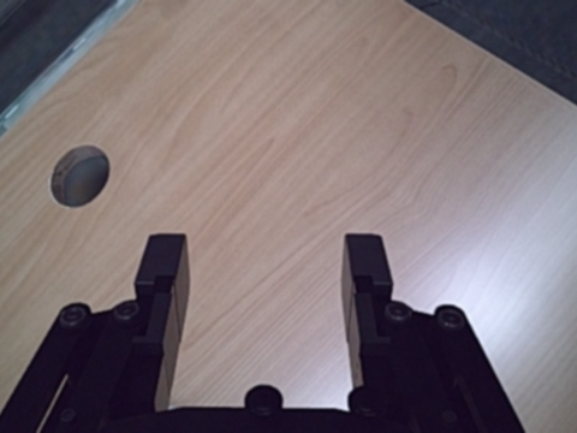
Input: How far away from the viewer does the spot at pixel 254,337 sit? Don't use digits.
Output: Four hundred eight millimetres
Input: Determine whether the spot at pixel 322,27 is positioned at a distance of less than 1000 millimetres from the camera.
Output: Yep
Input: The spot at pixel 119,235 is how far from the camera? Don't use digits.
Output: Four hundred sixty-one millimetres
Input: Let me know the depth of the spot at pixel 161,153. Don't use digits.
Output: Four hundred seventy-five millimetres
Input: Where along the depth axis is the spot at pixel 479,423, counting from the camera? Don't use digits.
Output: One hundred nine millimetres
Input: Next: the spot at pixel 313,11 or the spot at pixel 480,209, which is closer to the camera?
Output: The spot at pixel 480,209
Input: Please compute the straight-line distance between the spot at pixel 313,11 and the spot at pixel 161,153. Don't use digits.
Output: One hundred fifty millimetres
